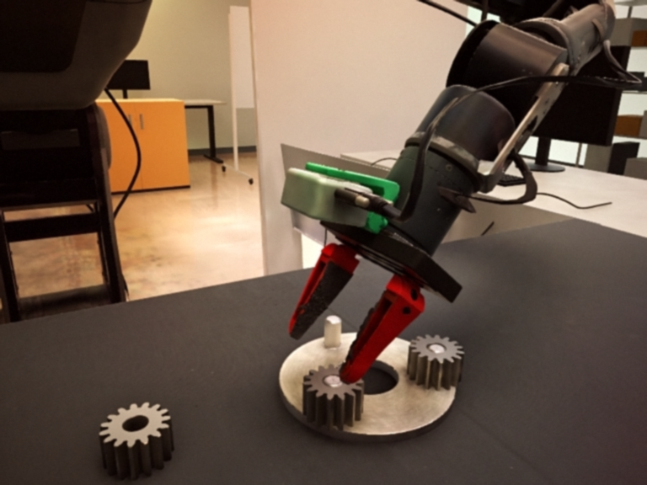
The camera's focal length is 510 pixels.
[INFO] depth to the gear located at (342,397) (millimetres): 330
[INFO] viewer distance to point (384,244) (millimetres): 317
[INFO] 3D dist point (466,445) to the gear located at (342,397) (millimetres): 90
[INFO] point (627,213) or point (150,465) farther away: point (627,213)
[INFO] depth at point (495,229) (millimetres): 1360
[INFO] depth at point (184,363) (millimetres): 426
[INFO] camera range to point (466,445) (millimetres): 338
